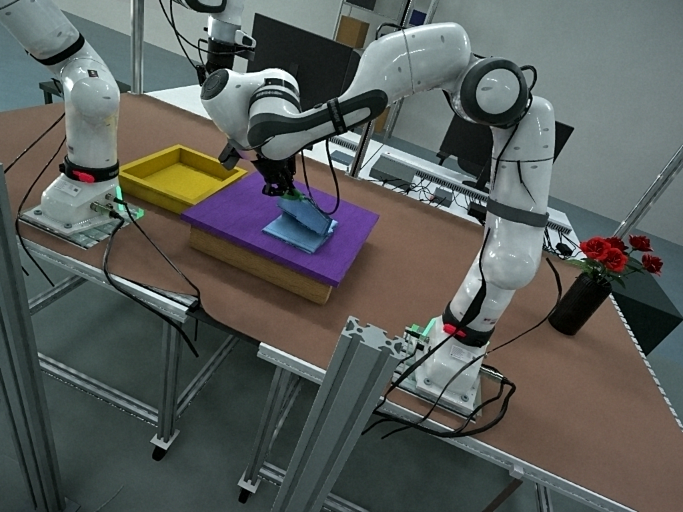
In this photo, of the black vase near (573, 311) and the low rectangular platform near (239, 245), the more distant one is the black vase.
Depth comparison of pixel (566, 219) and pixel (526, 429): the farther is pixel (566, 219).
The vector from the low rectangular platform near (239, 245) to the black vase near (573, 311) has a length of 1.04 m.
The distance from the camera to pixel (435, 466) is 1.62 m.
